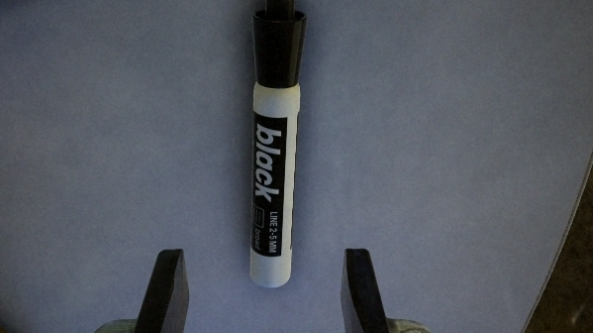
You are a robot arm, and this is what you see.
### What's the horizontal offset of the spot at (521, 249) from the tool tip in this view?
12.1 cm to the right

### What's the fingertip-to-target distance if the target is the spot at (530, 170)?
about 13.1 cm

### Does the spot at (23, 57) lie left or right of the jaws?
left

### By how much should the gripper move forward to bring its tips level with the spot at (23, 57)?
about 6.3 cm

